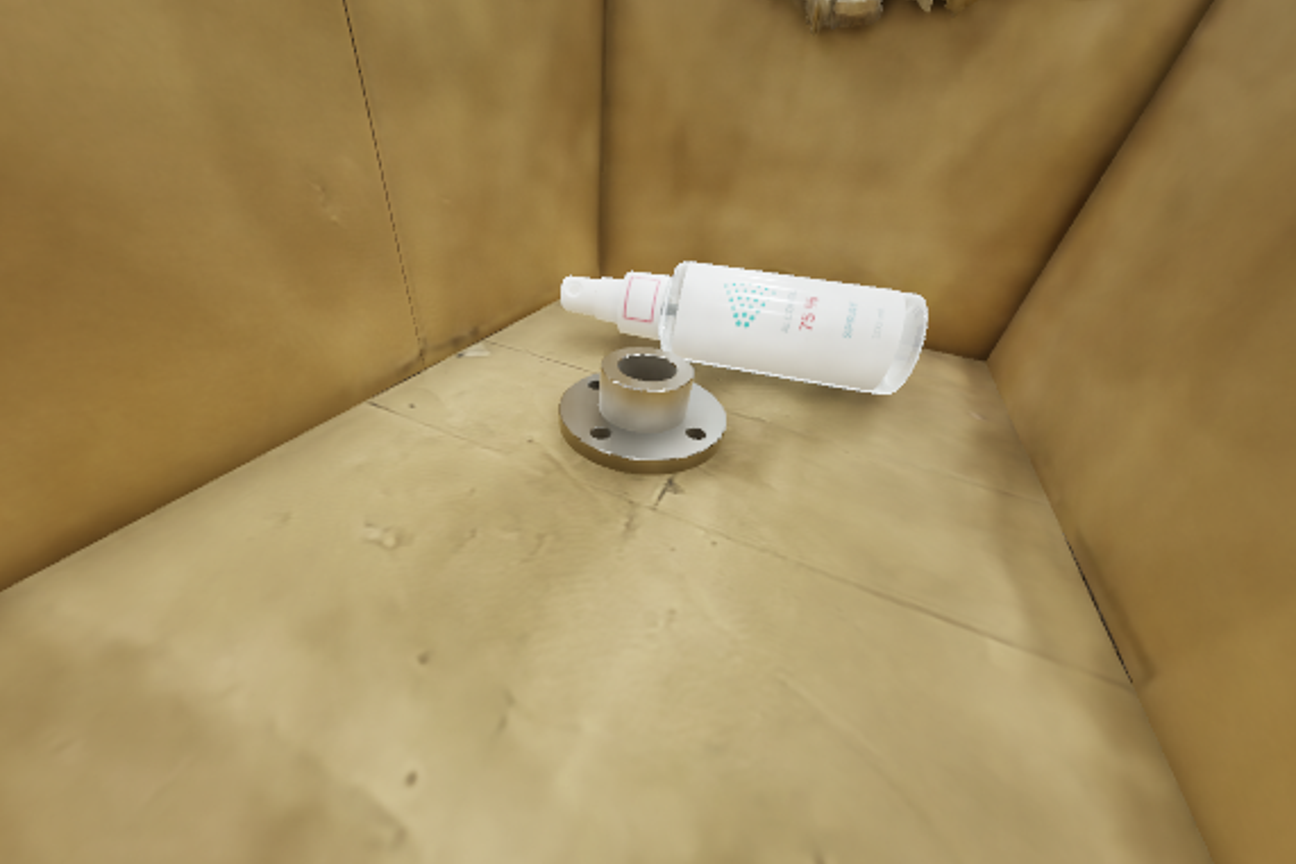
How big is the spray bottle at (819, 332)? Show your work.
True span ≈ 9.4 cm
Opposite edges: (660, 309), (921, 347)
Apparent span = √((921 − 660)² + (347 − 309)²) = 264 px
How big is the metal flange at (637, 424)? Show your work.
True span ≈ 4.1 cm
Opposite edges: (594, 462), (694, 375)
Apparent span = √((694 − 594)² + (462 − 375)²) = 133 px
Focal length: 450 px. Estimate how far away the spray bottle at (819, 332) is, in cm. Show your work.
Depth = focal length × true span ÷ apparent span = 450 × 9.4 ÷ 264 = 16.0 cm
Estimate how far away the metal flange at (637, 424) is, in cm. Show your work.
Depth = focal length × true span ÷ apparent span = 450 × 4.1 ÷ 133 = 13.9 cm
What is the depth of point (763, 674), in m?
0.090
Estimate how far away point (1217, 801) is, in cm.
7.3
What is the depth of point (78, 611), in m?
0.090
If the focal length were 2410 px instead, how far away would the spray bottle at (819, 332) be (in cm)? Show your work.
Depth = focal length × true span ÷ apparent span = 2410 × 9.4 ÷ 264 = 85.8 cm
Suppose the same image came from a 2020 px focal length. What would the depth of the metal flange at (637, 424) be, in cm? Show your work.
Depth = focal length × true span ÷ apparent span = 2020 × 4.1 ÷ 133 = 62.3 cm
